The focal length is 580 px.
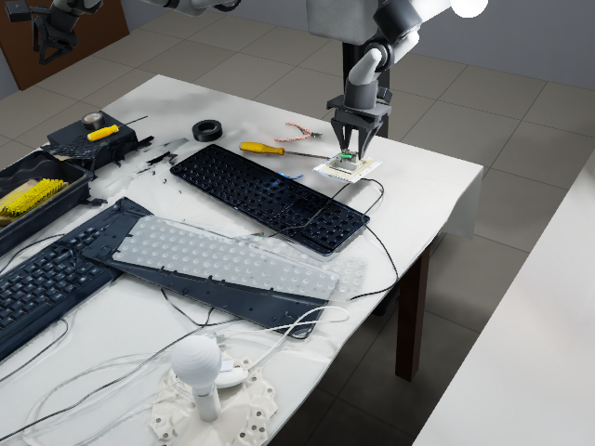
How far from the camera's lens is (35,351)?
90.2 centimetres

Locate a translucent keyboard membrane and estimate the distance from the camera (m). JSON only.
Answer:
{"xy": [339, 276], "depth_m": 0.950}

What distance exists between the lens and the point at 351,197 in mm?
1120

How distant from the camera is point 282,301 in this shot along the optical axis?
3.037 feet

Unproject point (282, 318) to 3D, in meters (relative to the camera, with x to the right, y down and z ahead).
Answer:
(-0.024, 0.147, 0.899)

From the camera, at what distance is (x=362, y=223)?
3.410 feet

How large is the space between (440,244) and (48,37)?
4.570 feet

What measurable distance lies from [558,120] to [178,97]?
6.061 feet

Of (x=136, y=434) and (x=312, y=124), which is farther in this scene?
(x=312, y=124)

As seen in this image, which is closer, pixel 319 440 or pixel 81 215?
pixel 81 215

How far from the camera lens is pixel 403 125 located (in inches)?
104.03

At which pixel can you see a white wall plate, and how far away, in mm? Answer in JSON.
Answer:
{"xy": [347, 167], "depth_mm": 1077}

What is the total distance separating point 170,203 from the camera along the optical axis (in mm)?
1152

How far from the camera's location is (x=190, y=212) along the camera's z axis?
1.125 meters

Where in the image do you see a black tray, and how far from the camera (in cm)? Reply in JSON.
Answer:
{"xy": [11, 177], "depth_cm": 118.3}

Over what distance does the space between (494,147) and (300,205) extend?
1.627m

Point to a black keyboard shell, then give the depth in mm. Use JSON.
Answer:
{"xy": [299, 201], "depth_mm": 1109}

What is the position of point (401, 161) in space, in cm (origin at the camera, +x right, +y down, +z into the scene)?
(21.5, -12.8, 119.6)

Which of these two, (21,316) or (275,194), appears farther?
(275,194)

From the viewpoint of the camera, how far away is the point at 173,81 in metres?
1.541

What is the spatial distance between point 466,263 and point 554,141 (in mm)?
866
